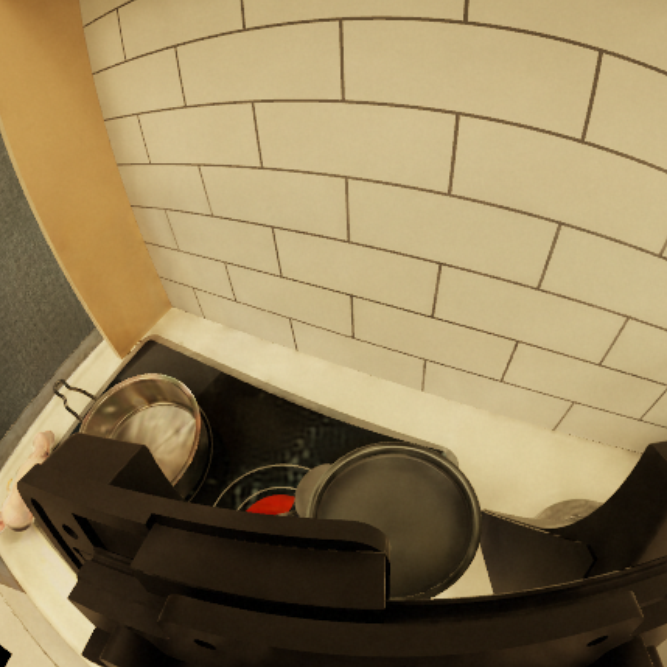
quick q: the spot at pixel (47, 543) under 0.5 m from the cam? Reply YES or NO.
YES.
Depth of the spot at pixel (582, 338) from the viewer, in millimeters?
About 164 mm from the camera.
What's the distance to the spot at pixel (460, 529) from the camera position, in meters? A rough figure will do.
0.12 m.
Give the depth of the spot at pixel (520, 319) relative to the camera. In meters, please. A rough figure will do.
Looks like 0.18 m.
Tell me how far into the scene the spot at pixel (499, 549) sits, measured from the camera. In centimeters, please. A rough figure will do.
Approximately 11 cm.
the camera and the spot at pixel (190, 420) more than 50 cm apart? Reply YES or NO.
NO.
